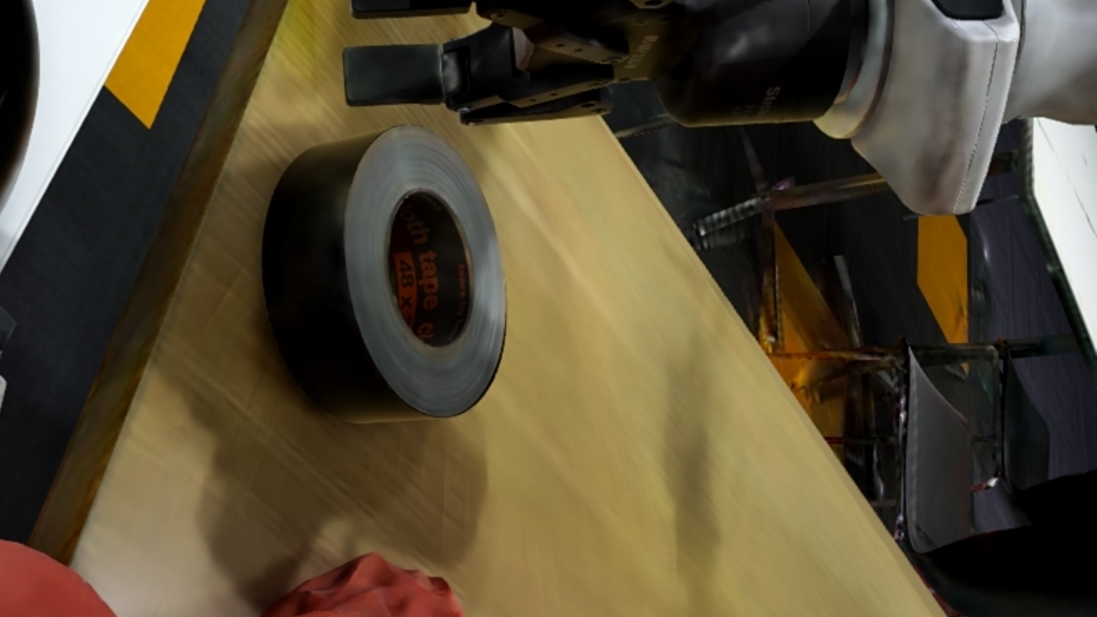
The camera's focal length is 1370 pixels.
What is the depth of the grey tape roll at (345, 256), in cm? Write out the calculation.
True span ≈ 13.9 cm
Opposite edges: (359, 134), (407, 420)
Apparent span = √((407 - 359)² + (420 - 134)²) = 290 px
Distance = focal length × true span / apparent span = 1370 × 13.9 / 290 = 65.7 cm
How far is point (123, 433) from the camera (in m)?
0.56
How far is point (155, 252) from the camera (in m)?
0.63
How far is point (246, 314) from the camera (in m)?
0.64
